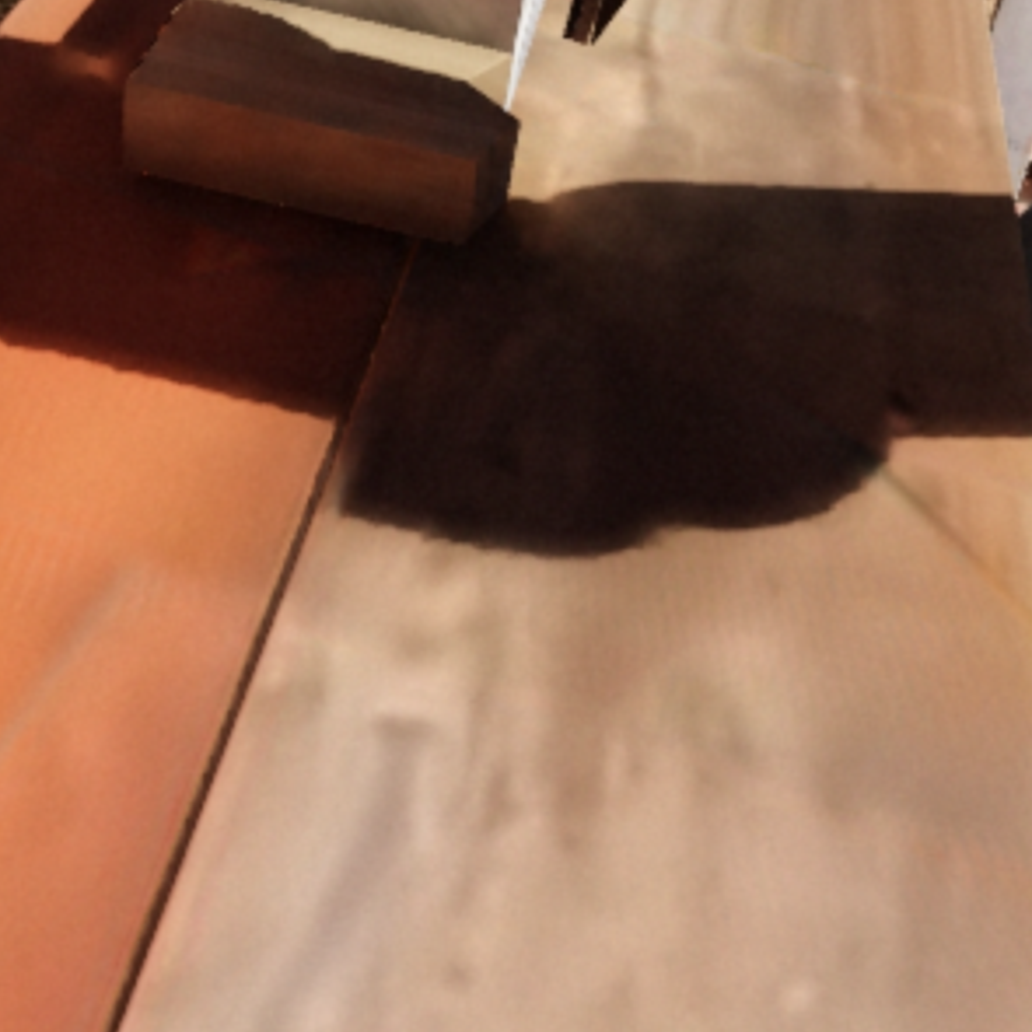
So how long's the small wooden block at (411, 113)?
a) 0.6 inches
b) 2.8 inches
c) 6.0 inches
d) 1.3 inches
b
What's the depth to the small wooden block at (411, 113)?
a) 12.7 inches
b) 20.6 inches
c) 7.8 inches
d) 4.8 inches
a
